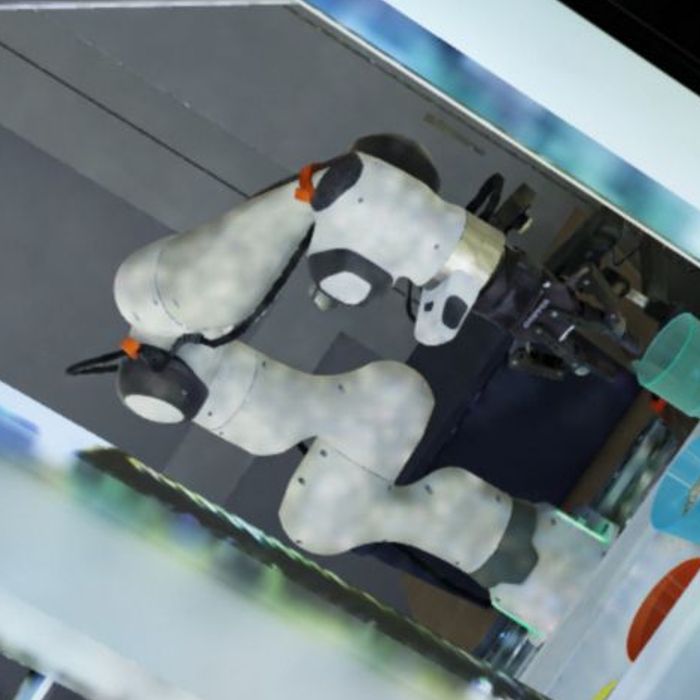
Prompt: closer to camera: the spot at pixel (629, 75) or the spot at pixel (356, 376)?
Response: the spot at pixel (629, 75)

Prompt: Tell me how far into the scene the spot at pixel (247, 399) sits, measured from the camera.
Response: roughly 9.4 ft

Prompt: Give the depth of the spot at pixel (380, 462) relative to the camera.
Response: roughly 9.7 ft

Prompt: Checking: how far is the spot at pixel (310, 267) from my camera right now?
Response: roughly 8.0 ft

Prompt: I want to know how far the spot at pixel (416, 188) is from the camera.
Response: roughly 7.7 ft

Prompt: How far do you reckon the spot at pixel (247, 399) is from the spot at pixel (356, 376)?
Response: roughly 0.5 ft

